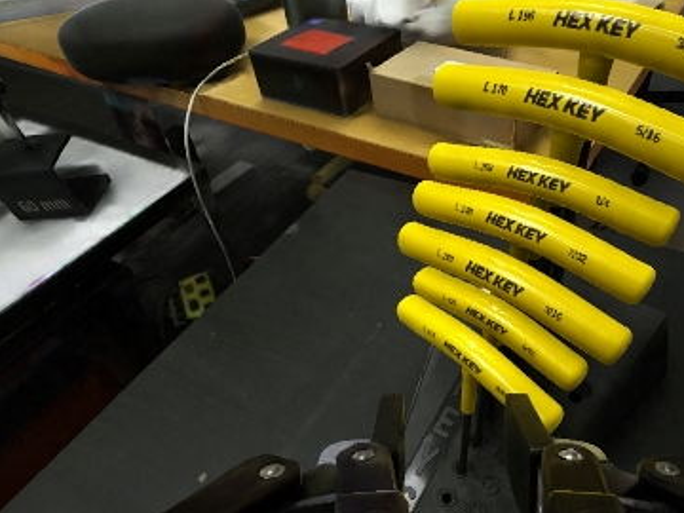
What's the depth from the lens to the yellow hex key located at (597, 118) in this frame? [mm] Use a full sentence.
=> The estimated depth of the yellow hex key located at (597, 118) from the camera is 180 mm.
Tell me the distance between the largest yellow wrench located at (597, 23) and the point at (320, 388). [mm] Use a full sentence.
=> The direct distance between the largest yellow wrench located at (597, 23) and the point at (320, 388) works out to 252 mm.
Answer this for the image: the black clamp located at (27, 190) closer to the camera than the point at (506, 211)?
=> nope
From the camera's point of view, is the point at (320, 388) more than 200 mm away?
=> yep
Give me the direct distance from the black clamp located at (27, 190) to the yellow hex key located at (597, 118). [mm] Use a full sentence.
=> Between the black clamp located at (27, 190) and the yellow hex key located at (597, 118), the distance is 632 mm.
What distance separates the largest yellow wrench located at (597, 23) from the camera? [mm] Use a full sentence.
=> The largest yellow wrench located at (597, 23) has a depth from the camera of 185 mm.
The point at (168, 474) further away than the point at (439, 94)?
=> yep
